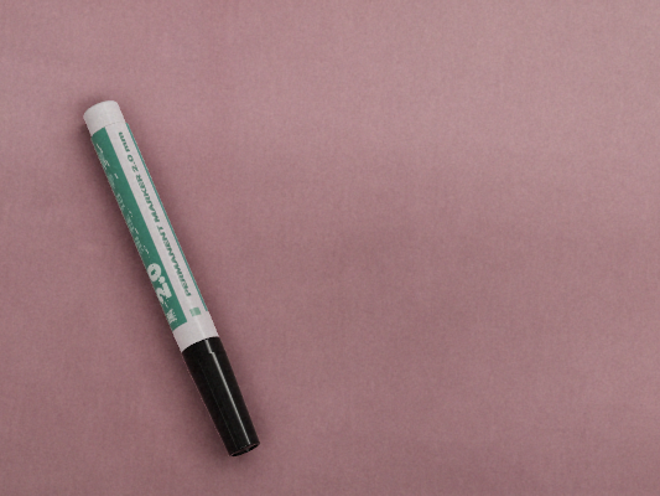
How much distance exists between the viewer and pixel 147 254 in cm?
80.6

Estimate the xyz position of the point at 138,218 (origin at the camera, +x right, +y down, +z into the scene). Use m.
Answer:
(-0.073, -0.011, 0.809)

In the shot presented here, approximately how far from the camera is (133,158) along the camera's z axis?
81.5 cm

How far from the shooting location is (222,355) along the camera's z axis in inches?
31.37

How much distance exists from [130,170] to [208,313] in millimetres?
62

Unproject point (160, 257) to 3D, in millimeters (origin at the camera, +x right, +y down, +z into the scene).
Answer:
(-64, 4, 804)

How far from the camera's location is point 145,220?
31.80 inches

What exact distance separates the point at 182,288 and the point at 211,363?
0.102ft

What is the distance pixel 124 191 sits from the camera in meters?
0.81

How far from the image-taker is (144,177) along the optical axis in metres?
0.81

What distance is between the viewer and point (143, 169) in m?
0.82

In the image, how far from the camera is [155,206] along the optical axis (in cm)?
81.1

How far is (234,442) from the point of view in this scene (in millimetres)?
788

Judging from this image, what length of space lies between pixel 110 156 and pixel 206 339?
0.264 feet

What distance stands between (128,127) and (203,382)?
0.10 m

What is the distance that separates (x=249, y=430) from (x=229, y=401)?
0.01m

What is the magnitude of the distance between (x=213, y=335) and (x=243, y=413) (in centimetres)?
3.2

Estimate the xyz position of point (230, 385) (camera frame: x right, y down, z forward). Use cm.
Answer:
(-3.7, 5.1, 79.3)
